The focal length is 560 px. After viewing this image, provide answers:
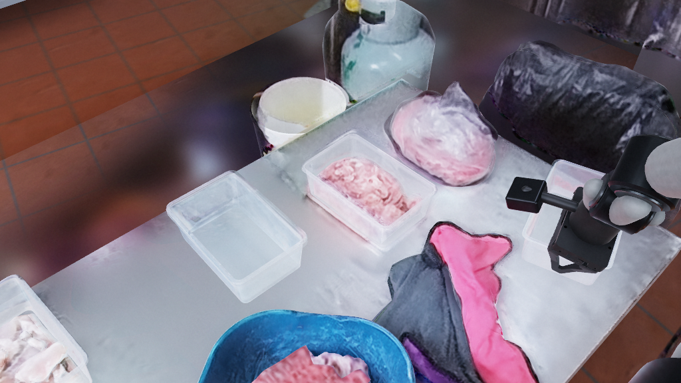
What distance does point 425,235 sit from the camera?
881mm

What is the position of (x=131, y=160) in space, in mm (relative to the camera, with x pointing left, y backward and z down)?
(793, -2136, -117)

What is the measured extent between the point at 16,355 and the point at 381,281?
48.6 centimetres

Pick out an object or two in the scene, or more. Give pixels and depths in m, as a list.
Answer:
- empty clear plastic box (264, 234): 0.871 m

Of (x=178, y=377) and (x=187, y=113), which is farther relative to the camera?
(x=187, y=113)

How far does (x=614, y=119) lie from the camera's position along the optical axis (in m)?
1.271

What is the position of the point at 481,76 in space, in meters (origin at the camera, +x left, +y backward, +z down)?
(-0.630, -2.526, -0.514)

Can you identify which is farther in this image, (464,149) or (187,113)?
(187,113)

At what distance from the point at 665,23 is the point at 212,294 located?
2145 mm

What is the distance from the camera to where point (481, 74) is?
2.537m

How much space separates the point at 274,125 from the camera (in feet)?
6.415

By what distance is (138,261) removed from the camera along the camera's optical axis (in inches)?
33.27

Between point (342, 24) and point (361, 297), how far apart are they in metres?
1.254

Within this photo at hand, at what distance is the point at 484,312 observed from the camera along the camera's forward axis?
73.2 cm

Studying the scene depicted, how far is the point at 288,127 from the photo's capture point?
6.550ft

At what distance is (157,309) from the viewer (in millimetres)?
786

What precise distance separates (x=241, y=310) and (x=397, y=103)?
54.2 cm
